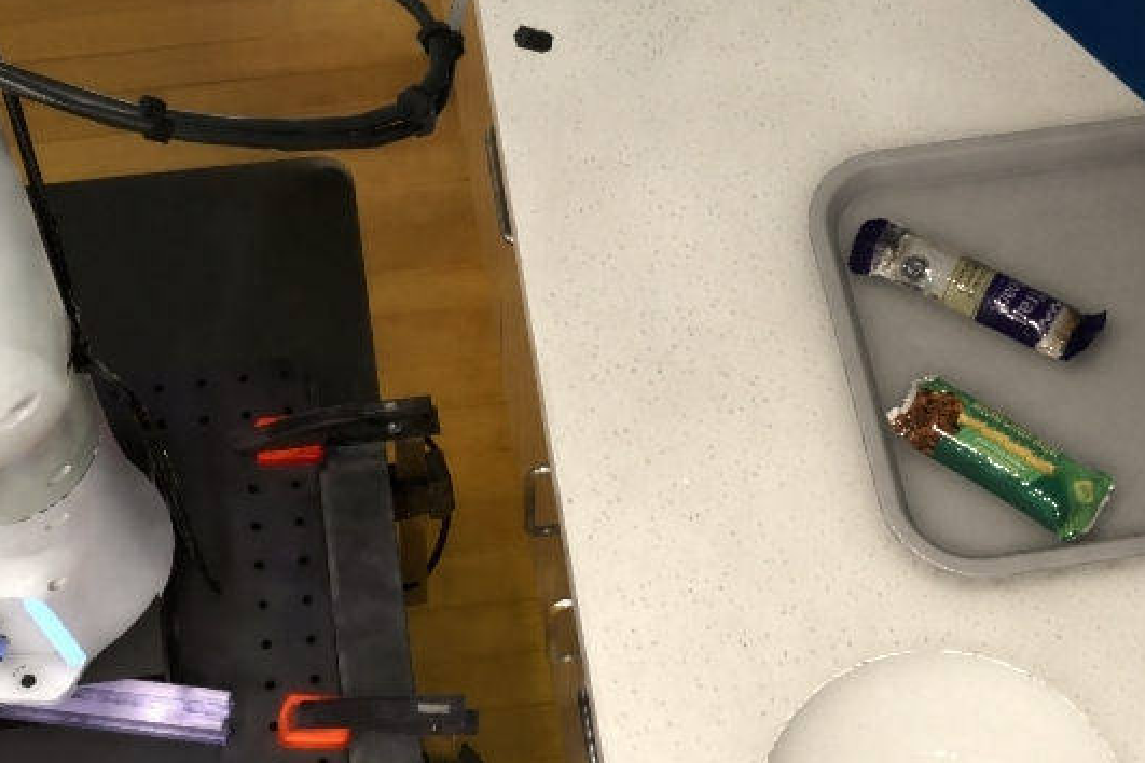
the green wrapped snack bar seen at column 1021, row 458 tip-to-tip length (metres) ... 0.13
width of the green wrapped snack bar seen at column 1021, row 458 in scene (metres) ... 0.04
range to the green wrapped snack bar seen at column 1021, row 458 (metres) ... 1.29
